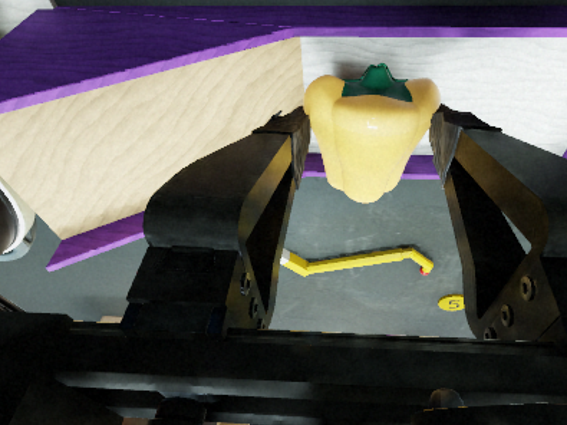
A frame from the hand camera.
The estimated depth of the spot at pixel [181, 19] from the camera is 144 mm.
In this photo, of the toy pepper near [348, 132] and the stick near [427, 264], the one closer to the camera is the toy pepper.
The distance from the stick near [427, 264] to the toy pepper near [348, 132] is 165 mm.
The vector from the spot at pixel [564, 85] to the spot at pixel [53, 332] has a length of 189 mm.
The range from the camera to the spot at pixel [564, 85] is 147 mm.
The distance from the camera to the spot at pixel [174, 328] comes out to 71 mm.
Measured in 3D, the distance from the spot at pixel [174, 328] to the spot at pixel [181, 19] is 118 mm.
